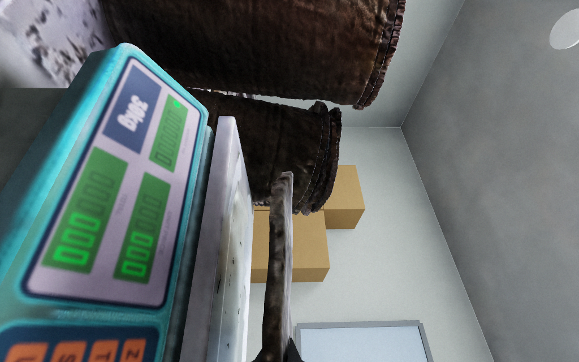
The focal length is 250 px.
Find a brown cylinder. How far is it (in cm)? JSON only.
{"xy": [367, 46], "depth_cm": 32.5}
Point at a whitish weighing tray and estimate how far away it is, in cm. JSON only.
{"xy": [217, 338], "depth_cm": 19.5}
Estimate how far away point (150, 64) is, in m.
0.21
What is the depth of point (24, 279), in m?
0.11
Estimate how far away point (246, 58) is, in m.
0.36
